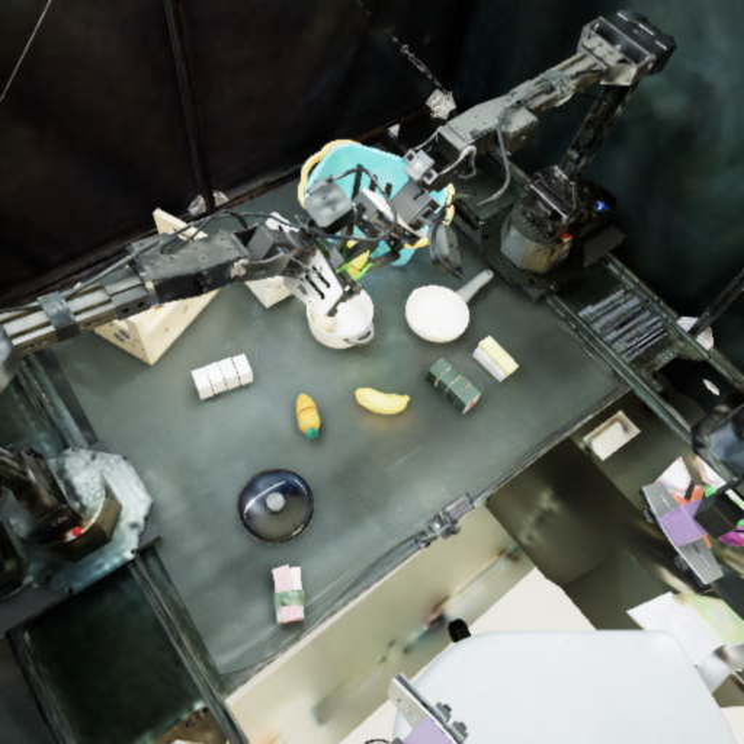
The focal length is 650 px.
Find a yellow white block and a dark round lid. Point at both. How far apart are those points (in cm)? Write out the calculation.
Yellow white block: at (497, 350), depth: about 114.5 cm
Dark round lid: at (268, 509), depth: about 98.8 cm
Difference in the image plane: about 45.2 cm
Depth difference = 114.5 - 98.8 = 15.7 cm
Distance = sqrt(difference in the image plane^2 + depth difference^2) = sqrt(45.2^2 + 15.7^2) = 47.8 cm
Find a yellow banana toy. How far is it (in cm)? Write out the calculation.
Location: (397, 401)
Edges: (356, 397), (405, 406)
Apparent size = sqrt((405 - 356)^2 + (406 - 397)^2) = 50 px
True size: about 8.3 cm
Distance = focal length * true size / apparent size = 650 * 8.3 / 50 = 107.9 cm
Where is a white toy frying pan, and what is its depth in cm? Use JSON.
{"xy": [451, 311], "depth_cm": 121.3}
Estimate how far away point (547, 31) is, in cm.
117.2
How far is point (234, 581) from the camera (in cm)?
94.4
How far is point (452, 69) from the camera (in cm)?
140.8
